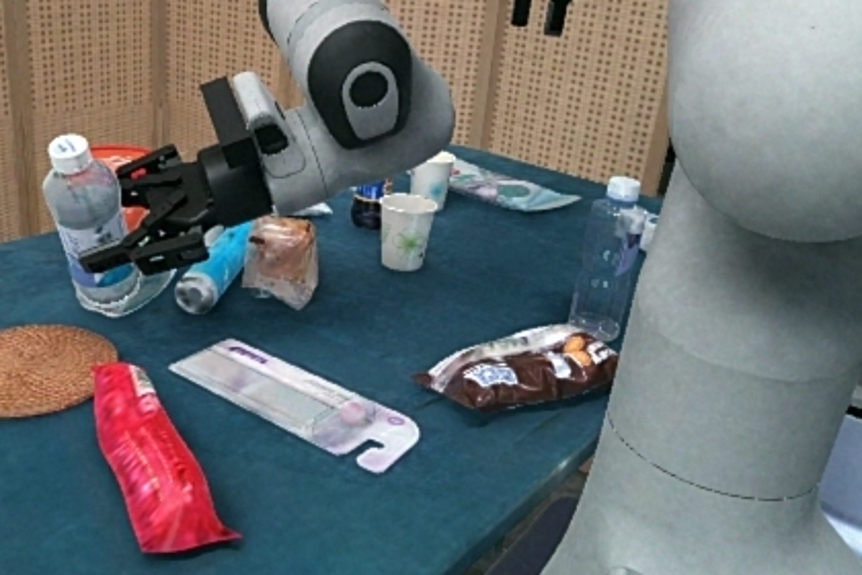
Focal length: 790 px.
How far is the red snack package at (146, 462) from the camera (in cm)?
56.6
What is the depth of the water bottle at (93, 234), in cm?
64.9
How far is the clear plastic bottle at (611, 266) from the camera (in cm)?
82.2
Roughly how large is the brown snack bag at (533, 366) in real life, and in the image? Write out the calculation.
True span ≈ 18.4 cm
Opposite edges: (428, 388), (612, 351)
Span in pixels = √((612 − 428)² + (388 − 351)²) = 188 px
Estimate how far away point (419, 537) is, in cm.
56.2
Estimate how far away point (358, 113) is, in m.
0.625
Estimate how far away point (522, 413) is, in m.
0.723
